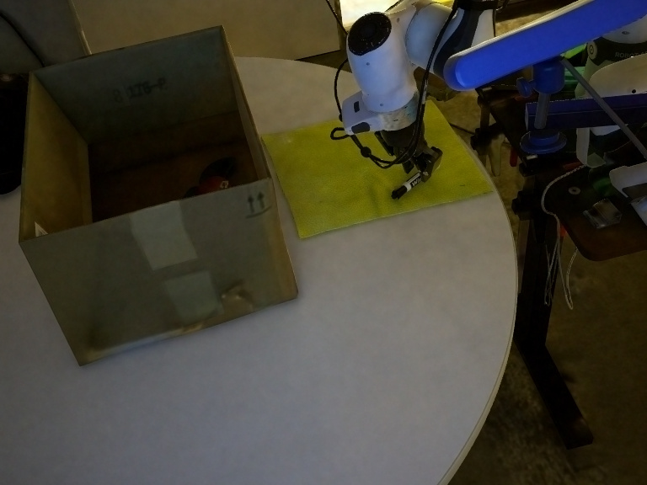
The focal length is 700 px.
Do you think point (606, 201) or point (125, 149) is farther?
point (125, 149)

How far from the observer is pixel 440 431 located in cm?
94.6

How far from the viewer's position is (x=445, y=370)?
1.013 metres

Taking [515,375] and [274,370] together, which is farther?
[515,375]

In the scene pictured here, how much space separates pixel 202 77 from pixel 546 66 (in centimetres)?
86.6

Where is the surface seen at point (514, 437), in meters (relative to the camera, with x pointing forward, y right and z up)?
(1.696, 0.465, -0.475)

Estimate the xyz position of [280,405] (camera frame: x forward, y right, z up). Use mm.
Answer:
(1008, -62, -236)

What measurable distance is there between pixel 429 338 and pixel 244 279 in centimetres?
29.7

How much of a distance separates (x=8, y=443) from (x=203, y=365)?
0.991 ft

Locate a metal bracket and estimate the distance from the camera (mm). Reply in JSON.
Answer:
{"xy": [612, 215], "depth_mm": 1132}

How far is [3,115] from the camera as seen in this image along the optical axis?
1.519 meters

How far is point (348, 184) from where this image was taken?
1319 mm

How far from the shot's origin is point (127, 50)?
1.263m

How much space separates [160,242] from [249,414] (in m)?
0.278

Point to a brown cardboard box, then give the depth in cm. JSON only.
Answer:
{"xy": [138, 146], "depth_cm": 141.1}

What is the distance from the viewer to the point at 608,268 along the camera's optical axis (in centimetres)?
202.1

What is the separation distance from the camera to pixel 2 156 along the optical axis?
4.822 feet

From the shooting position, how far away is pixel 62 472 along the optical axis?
978mm

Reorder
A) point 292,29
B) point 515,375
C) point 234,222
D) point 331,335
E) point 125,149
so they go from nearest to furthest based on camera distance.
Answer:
point 234,222 < point 331,335 < point 125,149 < point 515,375 < point 292,29
